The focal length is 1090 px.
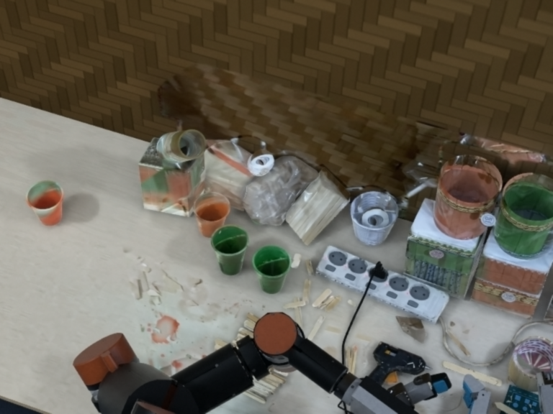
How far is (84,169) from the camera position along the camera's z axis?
222.1cm

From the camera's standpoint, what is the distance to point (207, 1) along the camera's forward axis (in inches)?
73.39

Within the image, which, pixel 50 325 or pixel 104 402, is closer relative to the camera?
pixel 104 402

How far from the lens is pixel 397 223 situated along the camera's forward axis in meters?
2.155

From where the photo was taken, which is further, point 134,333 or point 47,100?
point 47,100

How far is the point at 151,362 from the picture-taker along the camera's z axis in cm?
197.2

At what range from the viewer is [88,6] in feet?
6.517

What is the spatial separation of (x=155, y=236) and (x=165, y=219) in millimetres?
43

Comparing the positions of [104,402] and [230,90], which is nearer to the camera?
[104,402]

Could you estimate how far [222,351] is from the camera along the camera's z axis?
1.670m

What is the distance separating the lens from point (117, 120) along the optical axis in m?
2.244

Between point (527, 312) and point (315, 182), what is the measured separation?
1.523 feet

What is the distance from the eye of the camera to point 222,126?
213.3cm

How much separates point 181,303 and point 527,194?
26.12 inches

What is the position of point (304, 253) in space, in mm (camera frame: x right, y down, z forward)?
(54, 90, 2111)

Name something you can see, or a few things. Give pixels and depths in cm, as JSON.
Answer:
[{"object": "orange cup", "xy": [209, 221], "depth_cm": 204.9}, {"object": "wide orange pot", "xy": [471, 209], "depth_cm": 183.0}, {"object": "green plastic cup", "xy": [271, 262], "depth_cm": 205.1}, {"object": "patterned box", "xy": [171, 192], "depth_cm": 209.7}, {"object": "beige rectangular block", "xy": [319, 213], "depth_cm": 210.5}]

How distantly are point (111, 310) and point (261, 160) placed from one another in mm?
423

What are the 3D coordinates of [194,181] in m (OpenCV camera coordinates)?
(-0.157, -0.049, 2.098)
